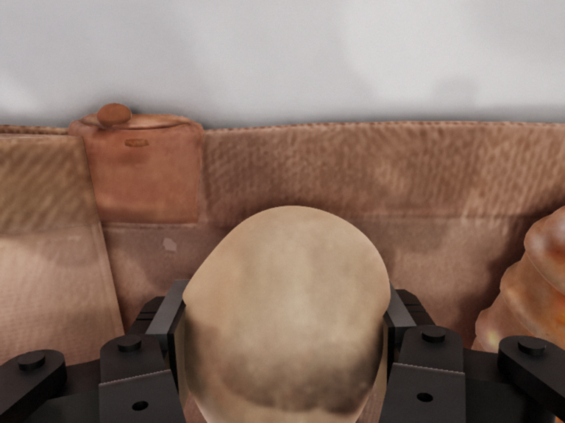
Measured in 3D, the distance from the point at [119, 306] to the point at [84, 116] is 7 cm.
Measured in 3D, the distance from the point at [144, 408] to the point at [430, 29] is 11 cm.
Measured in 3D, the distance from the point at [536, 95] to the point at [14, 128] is 14 cm.
